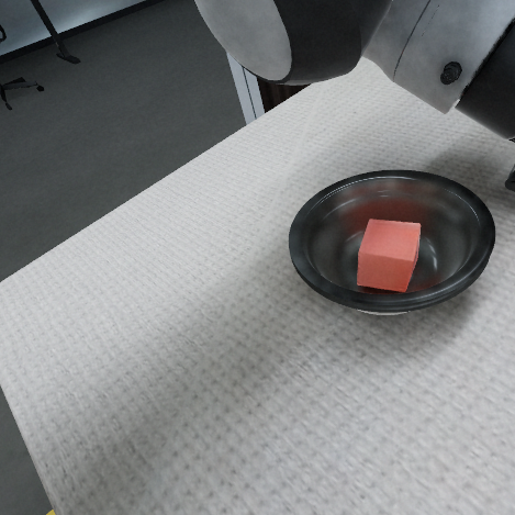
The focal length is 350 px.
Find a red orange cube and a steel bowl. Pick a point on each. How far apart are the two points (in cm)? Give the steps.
Red orange cube: at (394, 253), depth ≈ 23.0 cm
Steel bowl: at (446, 242), depth ≈ 26.0 cm
Gap in the image plane ≈ 4.8 cm
Depth gap = 26.0 − 23.0 = 3.0 cm
Total distance = √(gap in the image plane² + depth gap²) = √(4.8² + 3.0²) = 5.7 cm
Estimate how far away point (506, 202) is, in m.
0.307
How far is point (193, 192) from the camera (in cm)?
40.7
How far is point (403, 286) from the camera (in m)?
0.245
